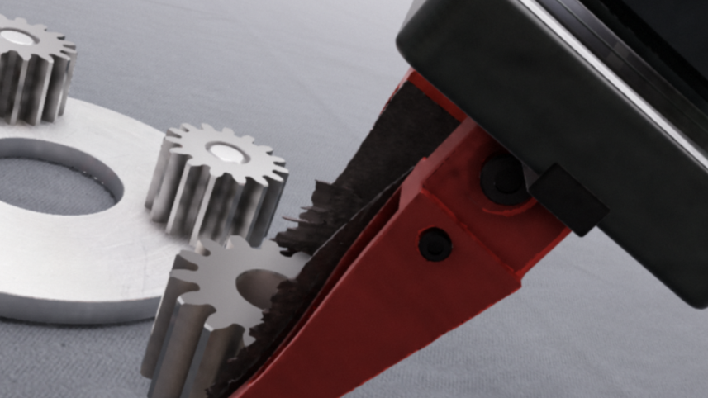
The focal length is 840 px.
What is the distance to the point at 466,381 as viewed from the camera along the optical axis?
0.877 feet

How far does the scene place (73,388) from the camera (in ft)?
0.66

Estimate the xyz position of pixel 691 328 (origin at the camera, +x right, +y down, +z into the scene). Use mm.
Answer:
(148, 57, 370)

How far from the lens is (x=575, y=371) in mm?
299

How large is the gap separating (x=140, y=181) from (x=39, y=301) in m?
0.08

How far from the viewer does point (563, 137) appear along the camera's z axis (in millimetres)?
96

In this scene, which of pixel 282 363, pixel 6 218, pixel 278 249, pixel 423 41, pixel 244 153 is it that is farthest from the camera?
pixel 244 153

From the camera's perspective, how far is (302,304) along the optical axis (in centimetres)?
14.5

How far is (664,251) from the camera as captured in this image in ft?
0.33

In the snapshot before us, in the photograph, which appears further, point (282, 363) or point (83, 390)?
point (83, 390)

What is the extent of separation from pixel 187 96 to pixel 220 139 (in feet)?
0.42

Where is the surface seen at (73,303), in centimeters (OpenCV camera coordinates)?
(-7.4, 2.7, 21.9)

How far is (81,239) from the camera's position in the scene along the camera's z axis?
24.5cm

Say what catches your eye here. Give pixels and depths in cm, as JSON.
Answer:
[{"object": "silver gear", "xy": [2, 76], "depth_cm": 28.4}]

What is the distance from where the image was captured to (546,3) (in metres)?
0.11

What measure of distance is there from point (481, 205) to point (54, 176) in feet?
0.68

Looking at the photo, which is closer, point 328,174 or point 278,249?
point 278,249
